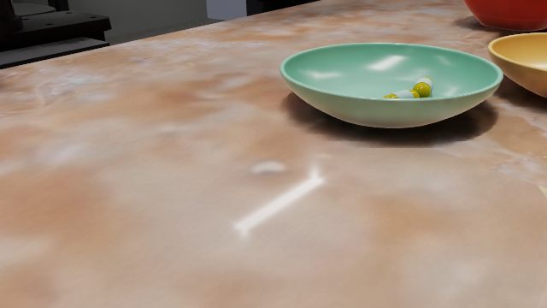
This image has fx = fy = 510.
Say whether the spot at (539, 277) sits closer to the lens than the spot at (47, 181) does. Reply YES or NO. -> YES.
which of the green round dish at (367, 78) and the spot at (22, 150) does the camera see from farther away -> The green round dish at (367, 78).
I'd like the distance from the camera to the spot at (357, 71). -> Approximately 272 mm.
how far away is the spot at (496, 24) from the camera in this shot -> Approximately 401 mm.
